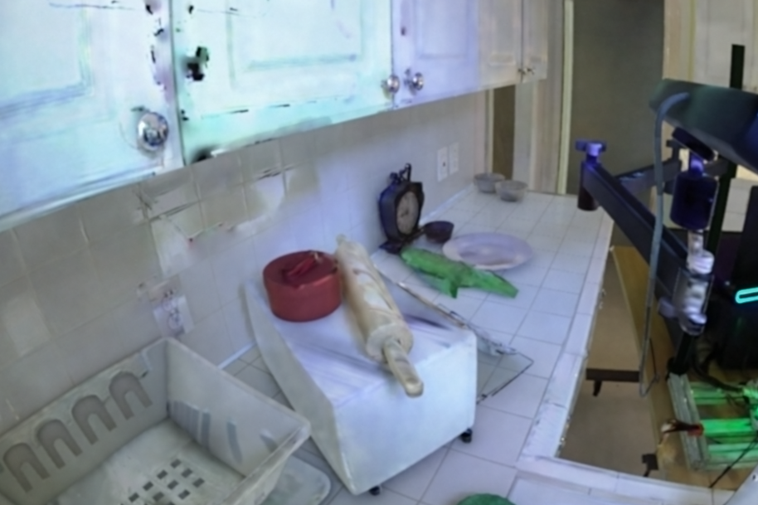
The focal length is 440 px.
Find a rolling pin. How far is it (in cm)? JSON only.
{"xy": [391, 327], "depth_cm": 51.1}
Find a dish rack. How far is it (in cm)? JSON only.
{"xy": [226, 444], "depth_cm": 54.7}
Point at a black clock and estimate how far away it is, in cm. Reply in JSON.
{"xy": [405, 212], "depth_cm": 127.7}
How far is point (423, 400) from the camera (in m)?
0.55
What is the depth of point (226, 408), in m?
0.56
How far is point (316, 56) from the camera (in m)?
0.50
